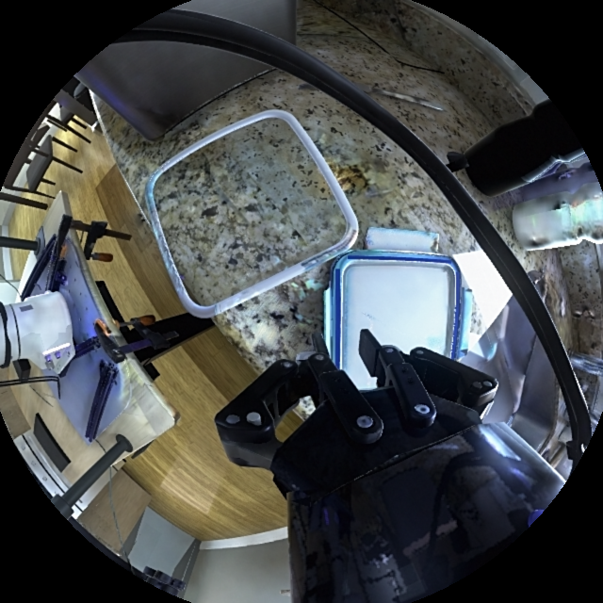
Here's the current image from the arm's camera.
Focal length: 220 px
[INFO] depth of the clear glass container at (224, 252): 227 millimetres
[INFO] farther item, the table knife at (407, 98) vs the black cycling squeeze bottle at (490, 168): The table knife
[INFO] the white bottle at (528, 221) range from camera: 194 millimetres
